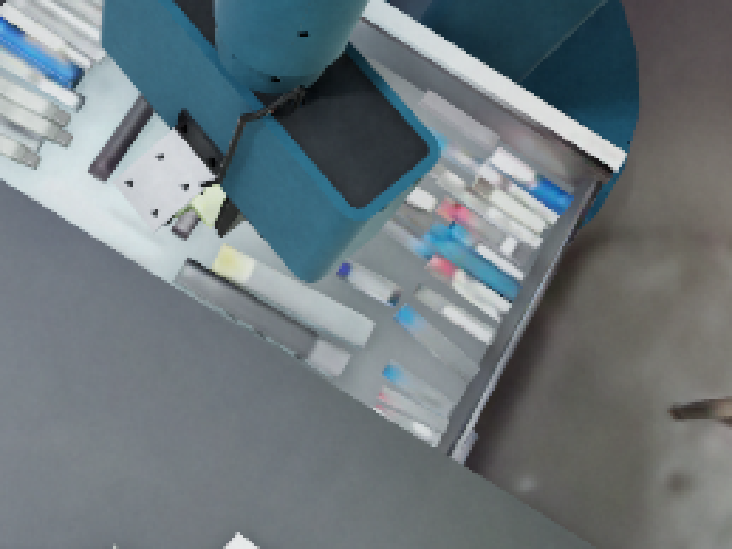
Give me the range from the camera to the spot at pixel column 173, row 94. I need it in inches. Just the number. 17.1
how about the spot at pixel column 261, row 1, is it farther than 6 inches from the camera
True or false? True.
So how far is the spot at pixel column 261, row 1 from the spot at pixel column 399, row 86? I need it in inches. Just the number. 30.1
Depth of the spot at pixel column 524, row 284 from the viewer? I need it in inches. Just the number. 42.2
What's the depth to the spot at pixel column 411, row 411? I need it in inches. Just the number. 40.5
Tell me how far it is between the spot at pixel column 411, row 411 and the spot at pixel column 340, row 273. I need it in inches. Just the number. 5.5
